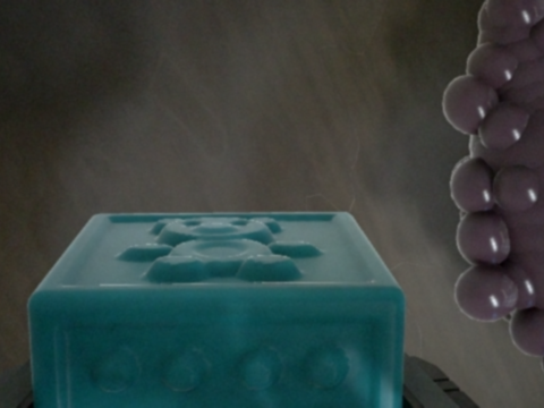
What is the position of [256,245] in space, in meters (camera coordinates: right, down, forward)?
(-0.003, 0.007, 0.134)

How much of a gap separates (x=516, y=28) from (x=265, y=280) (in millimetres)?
144

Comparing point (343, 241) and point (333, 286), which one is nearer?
point (333, 286)

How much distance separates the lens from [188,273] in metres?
0.12

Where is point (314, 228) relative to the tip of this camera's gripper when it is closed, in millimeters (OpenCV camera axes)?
(18, -29, 6)

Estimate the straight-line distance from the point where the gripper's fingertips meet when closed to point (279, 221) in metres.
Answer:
0.03

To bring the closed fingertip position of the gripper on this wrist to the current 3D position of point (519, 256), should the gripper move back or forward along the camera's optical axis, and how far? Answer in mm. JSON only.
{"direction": "forward", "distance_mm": 77}

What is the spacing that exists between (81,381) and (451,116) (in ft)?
0.49

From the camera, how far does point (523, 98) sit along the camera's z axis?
0.741 feet

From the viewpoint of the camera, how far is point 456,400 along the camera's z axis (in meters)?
0.13

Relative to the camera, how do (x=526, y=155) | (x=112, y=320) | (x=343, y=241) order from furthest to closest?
(x=526, y=155)
(x=343, y=241)
(x=112, y=320)

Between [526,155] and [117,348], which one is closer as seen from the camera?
[117,348]

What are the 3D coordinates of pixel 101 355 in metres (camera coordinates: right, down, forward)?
(-0.024, 0.022, 0.115)

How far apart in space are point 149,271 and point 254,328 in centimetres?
1.9

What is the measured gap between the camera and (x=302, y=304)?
0.374ft

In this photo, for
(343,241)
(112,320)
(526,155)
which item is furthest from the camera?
(526,155)

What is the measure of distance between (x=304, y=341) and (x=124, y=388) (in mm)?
27

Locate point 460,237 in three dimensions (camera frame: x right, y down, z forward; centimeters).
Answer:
(5.5, 1.0, 23.2)

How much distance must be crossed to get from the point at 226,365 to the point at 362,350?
0.065ft

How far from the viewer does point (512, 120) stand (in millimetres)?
223

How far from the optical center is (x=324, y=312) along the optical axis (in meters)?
0.11

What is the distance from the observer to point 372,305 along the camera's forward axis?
4.51 inches

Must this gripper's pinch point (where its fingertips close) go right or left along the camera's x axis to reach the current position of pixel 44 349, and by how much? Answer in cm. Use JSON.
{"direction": "left", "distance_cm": 2.3}

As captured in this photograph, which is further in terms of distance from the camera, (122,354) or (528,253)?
(528,253)

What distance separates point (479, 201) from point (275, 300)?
5.07 inches

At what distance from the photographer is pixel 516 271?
22.7 cm

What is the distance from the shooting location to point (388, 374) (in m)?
0.12
